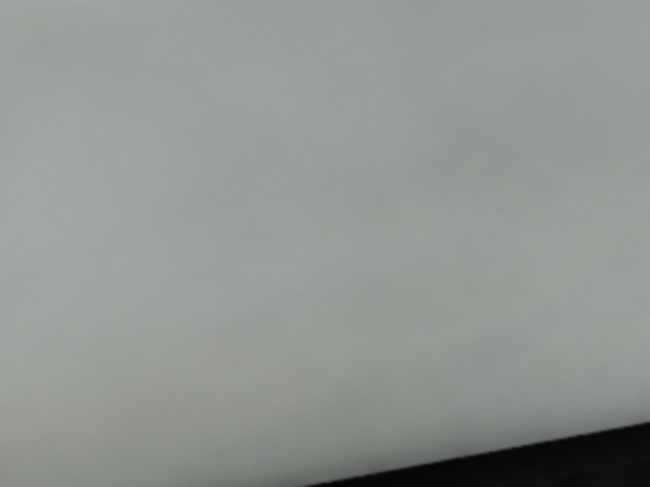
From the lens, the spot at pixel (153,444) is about 0.230 meters away.
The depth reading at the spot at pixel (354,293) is 0.213 meters.
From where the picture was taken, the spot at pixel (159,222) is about 0.191 meters away.
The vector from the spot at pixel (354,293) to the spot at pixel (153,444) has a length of 0.043 meters.
